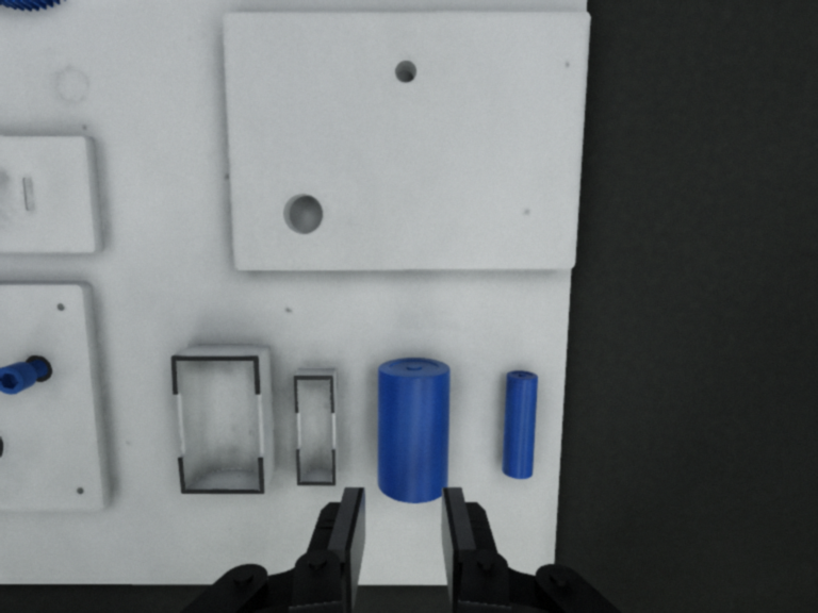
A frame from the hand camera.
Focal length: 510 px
(1) Determine the lateral and vertical displacement of the end effector required to align it with the thin blue rod at (526, 386) in the gripper's frame. Don't use digits.
Solution: Right six centimetres / up three centimetres
(2) How should I move — left/right, up/down — so the gripper aims at the spot at (230, 92)? Don't use digits.
Solution: Left seven centimetres / up sixteen centimetres
(3) how far do I still have to push forward to be even with the thin blue rod at (526, 386)
Don't use digits.
Solution: Six centimetres
(4) Self-check: in my camera frame, up or down to aim at the large blue cylinder at (420, 408)?
Solution: Up
